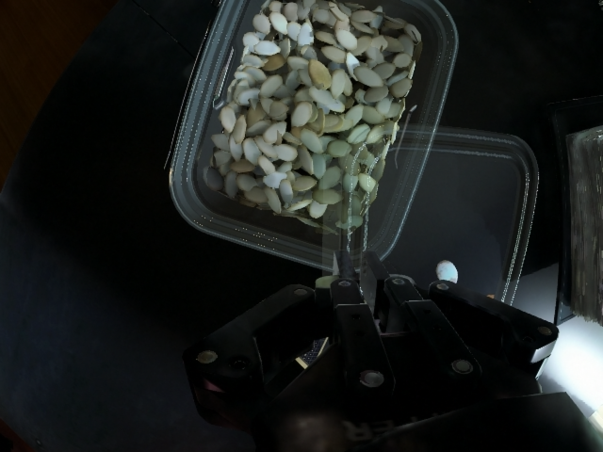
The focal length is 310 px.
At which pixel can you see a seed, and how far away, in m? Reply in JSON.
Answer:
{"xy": [314, 72], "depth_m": 0.170}

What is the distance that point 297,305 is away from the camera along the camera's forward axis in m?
0.11

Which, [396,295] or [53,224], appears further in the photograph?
[53,224]

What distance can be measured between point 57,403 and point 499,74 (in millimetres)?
711

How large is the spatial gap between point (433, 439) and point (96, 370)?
1.337ft

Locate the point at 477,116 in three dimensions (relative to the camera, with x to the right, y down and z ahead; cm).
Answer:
(14.8, -9.2, 21.9)

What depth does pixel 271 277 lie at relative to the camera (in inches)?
10.09

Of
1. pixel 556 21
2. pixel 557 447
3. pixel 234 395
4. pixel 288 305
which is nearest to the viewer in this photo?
pixel 557 447

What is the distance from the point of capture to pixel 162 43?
20.7 centimetres

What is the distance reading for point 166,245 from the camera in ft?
0.82

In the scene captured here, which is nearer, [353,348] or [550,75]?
[353,348]

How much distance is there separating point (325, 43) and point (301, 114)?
0.06 m

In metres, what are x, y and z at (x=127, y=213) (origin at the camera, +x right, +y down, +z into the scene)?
(-0.154, -0.011, 0.244)

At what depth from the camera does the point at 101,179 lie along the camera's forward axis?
23.6 cm

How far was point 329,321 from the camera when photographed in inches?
4.86

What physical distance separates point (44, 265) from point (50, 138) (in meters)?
0.14

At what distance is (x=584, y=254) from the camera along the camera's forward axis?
188mm

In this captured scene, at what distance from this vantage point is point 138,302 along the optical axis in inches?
10.49
